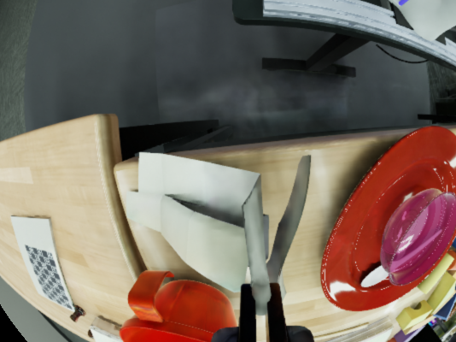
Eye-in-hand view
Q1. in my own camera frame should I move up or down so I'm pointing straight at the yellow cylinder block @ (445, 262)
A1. down

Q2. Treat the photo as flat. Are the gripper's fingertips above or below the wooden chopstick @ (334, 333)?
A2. above

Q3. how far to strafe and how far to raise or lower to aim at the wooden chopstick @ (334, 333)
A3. 14.0 centimeters to the right / 25.7 centimeters down

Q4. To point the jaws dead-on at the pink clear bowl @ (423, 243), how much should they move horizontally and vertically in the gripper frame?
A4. 22.6 centimeters to the right / 6.6 centimeters down

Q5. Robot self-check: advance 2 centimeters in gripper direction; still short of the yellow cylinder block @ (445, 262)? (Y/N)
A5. Y

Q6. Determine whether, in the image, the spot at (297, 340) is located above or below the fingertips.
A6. below

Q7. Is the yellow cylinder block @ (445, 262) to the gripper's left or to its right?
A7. right

